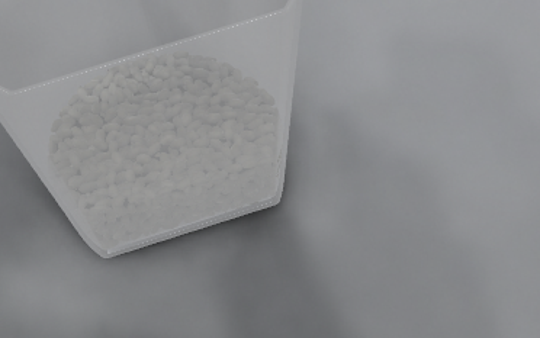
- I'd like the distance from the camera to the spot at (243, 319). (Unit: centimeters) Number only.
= 19.3
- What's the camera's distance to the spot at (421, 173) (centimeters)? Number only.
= 21.2
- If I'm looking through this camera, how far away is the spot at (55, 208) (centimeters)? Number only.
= 21.0
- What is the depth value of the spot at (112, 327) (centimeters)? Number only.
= 19.2
